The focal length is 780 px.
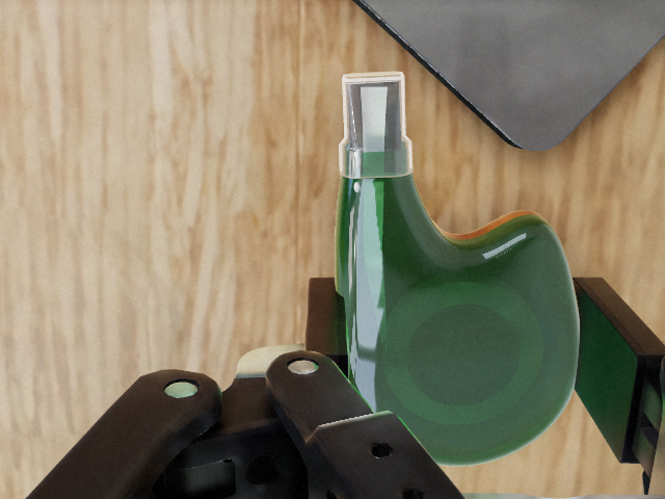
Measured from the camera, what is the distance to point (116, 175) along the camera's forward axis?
19.1 cm

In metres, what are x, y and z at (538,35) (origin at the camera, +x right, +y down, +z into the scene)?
(0.047, -0.048, 0.178)

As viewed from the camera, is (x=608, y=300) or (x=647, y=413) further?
(x=608, y=300)

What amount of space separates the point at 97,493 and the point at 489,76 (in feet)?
0.421

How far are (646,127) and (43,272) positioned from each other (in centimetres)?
15.5

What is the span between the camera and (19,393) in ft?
0.687

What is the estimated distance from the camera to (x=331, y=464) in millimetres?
94

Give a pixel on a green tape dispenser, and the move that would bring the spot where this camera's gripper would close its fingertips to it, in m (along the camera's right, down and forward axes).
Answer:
[475,343], offset (0.003, 0.004, -0.016)

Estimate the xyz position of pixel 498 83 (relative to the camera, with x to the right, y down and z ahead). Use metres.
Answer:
(0.038, -0.038, 0.181)

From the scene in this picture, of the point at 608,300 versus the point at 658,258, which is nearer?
the point at 608,300

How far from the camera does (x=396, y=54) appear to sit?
0.606 ft

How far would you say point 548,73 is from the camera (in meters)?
0.181

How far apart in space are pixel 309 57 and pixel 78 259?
77 mm

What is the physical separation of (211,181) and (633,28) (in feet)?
0.343

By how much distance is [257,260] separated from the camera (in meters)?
0.200

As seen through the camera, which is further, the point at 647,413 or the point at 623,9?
the point at 623,9

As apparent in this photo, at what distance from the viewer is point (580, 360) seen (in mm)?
159

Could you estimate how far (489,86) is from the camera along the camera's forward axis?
18.1 centimetres
